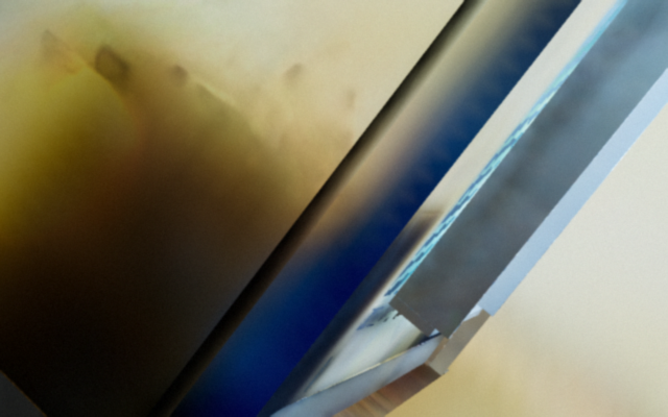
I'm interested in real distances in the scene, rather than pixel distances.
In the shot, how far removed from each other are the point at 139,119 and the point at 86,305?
1.004ft

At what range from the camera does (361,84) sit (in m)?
1.523

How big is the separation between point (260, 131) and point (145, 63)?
22.5cm

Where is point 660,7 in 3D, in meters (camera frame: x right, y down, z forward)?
(0.762, -0.469, 2.432)

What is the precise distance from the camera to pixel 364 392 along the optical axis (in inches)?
133.22

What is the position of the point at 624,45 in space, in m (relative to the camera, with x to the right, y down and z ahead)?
(0.684, -0.385, 2.451)

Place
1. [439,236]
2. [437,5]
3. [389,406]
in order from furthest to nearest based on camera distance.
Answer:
[389,406], [439,236], [437,5]

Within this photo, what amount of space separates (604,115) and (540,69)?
393 millimetres

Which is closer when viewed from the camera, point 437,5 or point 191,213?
point 437,5

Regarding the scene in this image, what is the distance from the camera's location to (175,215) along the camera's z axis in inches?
63.07

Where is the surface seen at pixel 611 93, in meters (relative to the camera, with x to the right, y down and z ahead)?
(0.654, -0.272, 2.456)

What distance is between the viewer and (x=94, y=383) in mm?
1630

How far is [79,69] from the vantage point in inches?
65.50

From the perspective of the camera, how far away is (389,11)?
1.516 meters

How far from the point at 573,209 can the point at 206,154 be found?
1.927 m

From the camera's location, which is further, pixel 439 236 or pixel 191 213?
pixel 439 236

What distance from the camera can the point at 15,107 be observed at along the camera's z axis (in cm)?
169.6

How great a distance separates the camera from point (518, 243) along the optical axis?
8.221 feet

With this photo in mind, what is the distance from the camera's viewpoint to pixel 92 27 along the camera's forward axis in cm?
166.0

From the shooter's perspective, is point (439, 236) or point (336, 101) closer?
point (336, 101)

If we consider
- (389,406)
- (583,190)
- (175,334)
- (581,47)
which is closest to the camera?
(175,334)

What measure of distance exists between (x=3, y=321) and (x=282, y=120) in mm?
569

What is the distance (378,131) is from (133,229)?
0.430 metres
